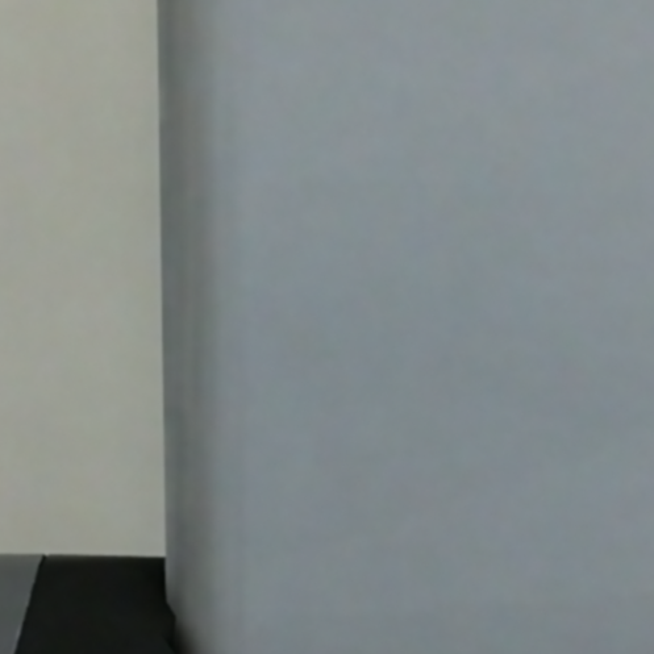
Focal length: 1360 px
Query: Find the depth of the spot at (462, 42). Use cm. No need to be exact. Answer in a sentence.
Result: The camera is 7 centimetres from the spot at (462, 42).
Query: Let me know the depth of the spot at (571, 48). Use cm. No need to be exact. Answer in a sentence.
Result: It's 7 centimetres away.
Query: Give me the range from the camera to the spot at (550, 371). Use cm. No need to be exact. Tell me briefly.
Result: Close to 7 centimetres.
